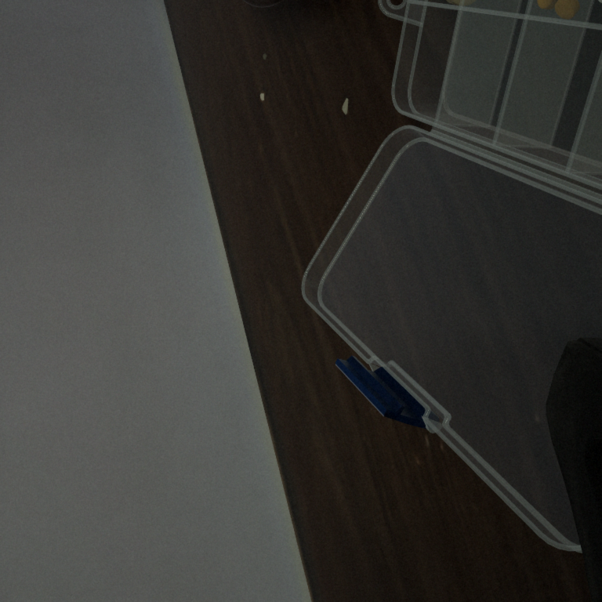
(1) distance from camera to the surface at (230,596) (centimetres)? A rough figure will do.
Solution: Around 37cm.
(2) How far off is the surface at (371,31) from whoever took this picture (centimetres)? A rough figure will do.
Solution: Around 25cm.
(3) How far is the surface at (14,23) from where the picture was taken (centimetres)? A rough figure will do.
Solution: Around 48cm.
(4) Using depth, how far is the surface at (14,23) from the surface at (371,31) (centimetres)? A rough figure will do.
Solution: Around 34cm.
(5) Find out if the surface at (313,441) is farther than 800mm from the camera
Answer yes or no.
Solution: No.
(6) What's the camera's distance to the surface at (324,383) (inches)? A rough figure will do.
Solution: Around 12in.
